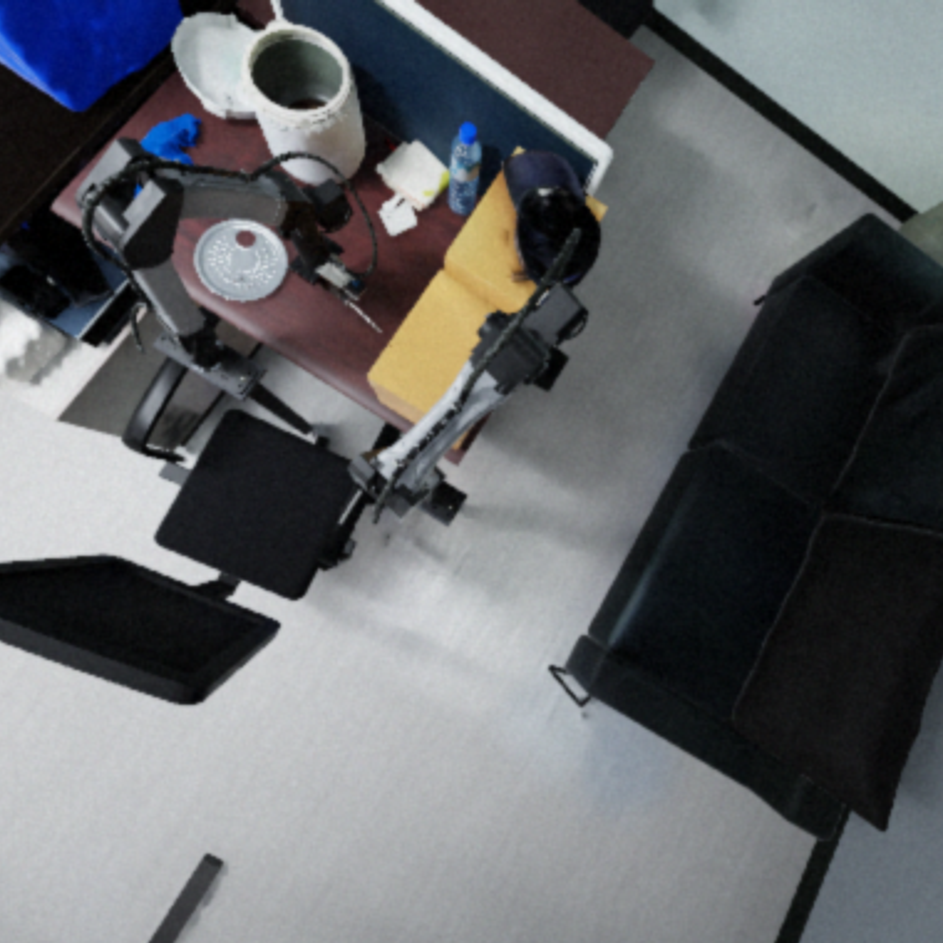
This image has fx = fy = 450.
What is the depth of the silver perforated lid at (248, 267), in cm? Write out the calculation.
True size ≈ 18.8 cm
Opposite edges: (209, 228), (272, 291)
Size in pixels = √((272 − 209)² + (291 − 228)²) = 89 px
Depth = focal length × true size ÷ size in pixels = 450 × 18.8 ÷ 89 = 95.1 cm
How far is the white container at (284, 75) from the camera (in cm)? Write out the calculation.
True size ≈ 20.4 cm
Opposite edges: (259, 121), (354, 80)
Size in pixels = √((354 − 259)² + (121 − 80)²) = 103 px
Depth = focal length × true size ÷ size in pixels = 450 × 20.4 ÷ 103 = 89.1 cm
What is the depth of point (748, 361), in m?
1.692
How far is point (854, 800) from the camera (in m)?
1.116
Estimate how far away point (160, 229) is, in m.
0.594
